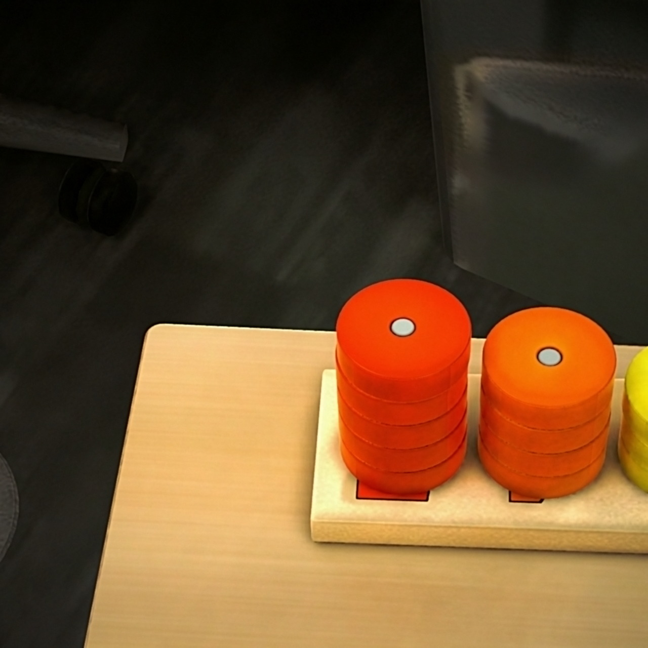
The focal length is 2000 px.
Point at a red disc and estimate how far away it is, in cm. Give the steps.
Location: (425, 358)
Opposite edges: (336, 340), (471, 340)
Size in pixels = 471 - 336 = 135 px
Real size ≈ 3.7 cm
Distance from the camera = focal length · real size / size in pixels = 2000 · 3.7 / 135 = 54.8 cm
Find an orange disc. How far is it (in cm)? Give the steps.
Location: (594, 351)
Opposite edges: (482, 363), (614, 374)
Size in pixels = √((614 - 482)² + (374 - 363)²) = 132 px
Real size ≈ 3.7 cm
Distance from the camera = focal length · real size / size in pixels = 2000 · 3.7 / 132 = 56.1 cm
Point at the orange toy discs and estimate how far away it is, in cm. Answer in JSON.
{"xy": [572, 482], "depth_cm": 57.2}
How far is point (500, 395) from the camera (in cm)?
55.2
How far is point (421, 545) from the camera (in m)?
0.581
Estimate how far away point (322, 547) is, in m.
0.581
